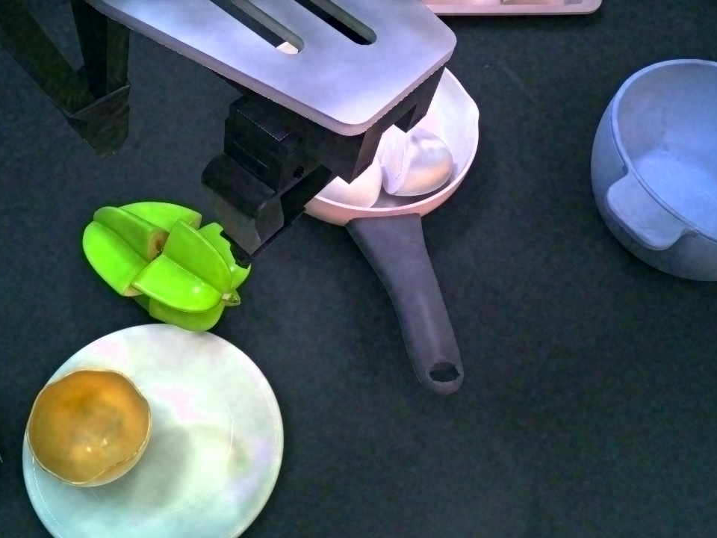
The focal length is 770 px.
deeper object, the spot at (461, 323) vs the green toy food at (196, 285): The spot at (461, 323).
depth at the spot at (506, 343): 0.364 metres.
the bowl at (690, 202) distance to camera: 0.426 metres.
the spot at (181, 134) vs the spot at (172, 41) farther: The spot at (181, 134).
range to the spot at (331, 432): 0.328 metres.
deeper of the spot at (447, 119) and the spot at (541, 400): The spot at (447, 119).
